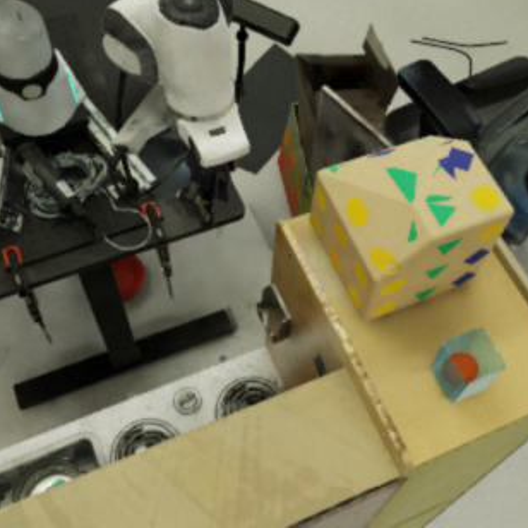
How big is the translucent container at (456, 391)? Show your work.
Real span ≈ 8.7 cm
Edges: (437, 381), (495, 348)
Apparent span = sqrt((495 - 437)^2 + (381 - 348)^2) = 67 px
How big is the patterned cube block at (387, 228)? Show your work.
Real span ≈ 24.4 cm
Edges: (325, 252), (498, 186)
Apparent span = sqrt((498 - 325)^2 + (252 - 186)^2) = 185 px
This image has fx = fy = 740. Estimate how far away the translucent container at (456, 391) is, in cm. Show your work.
Distance from the camera = focal length * real span / apparent span = 740 * 8.7 / 67 = 96.1 cm
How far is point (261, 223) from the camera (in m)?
2.258
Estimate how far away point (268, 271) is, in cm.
217.5
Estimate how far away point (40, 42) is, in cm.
127.9
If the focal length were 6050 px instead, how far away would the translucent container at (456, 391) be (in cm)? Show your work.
Distance from the camera = focal length * real span / apparent span = 6050 * 8.7 / 67 = 785.6 cm
